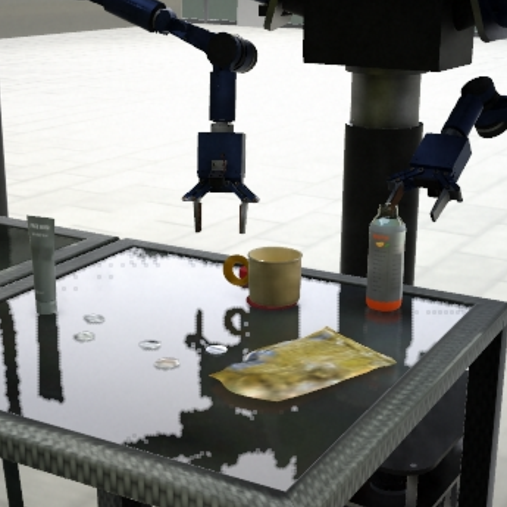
### What's the grey drink bottle at pixel (393,243)'s width?
0.06 m

### how long the grey drink bottle at pixel (393,243) in real life
0.18 m

### What's the range from the camera to the grey tube at pixel (44,260)?
1.58 m

### Who's farther from the camera here, the grey drink bottle at pixel (393,243) or the yellow snack packet?
the grey drink bottle

